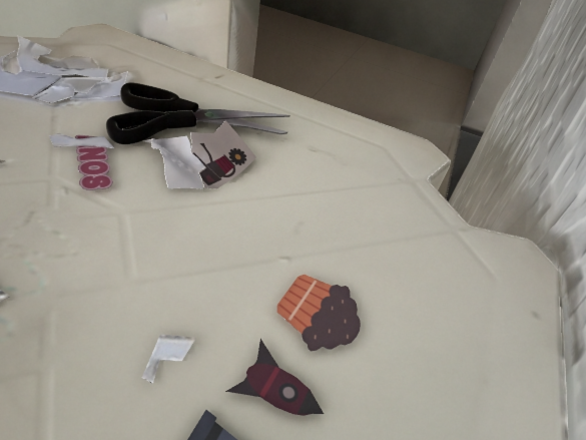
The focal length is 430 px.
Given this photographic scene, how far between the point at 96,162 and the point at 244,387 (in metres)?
0.199

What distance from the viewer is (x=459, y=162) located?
5.143 ft

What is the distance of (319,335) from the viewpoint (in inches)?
9.36

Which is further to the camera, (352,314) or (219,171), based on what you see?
(219,171)

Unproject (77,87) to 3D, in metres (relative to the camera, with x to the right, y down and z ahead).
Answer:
(-0.191, -0.117, 0.382)

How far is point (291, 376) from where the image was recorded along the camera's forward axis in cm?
21.8

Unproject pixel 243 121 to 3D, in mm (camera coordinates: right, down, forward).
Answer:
(-43, -86, 377)

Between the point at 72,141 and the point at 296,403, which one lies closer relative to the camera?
the point at 296,403

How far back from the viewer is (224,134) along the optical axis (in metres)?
0.346

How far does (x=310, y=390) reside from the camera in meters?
0.214

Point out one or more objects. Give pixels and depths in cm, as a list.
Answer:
- dark red cutout [298, 401]: 20.9 cm
- white scrap [174, 351]: 21.9 cm
- black handled scissors [164, 114]: 35.6 cm
- maroon name cutout [91, 158]: 31.5 cm
- cupcake cutout [318, 302]: 25.4 cm

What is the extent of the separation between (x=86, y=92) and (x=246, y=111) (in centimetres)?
14.0

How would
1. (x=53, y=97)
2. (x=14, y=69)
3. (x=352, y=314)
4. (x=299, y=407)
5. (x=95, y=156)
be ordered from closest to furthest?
1. (x=299, y=407)
2. (x=352, y=314)
3. (x=95, y=156)
4. (x=53, y=97)
5. (x=14, y=69)

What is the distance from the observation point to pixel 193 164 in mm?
326

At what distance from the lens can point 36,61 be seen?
15.40 inches

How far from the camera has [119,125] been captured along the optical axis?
34.5 centimetres

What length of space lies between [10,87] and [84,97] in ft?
0.194

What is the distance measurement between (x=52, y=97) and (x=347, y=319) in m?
0.306
